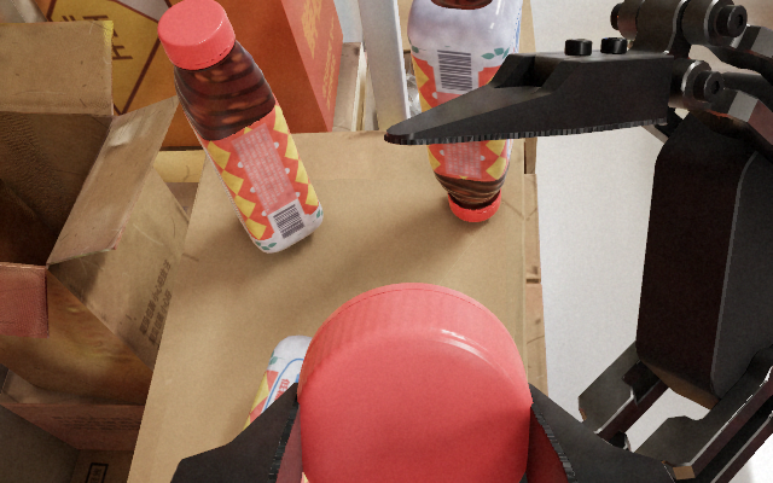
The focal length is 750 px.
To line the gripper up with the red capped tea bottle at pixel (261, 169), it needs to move 8.6 centimeters left.
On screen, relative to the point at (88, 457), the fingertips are higher.
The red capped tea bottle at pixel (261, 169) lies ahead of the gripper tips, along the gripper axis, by 36.1 centimeters.
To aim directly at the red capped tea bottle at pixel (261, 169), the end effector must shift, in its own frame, down.
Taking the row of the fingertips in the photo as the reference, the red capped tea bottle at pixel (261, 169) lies above it.
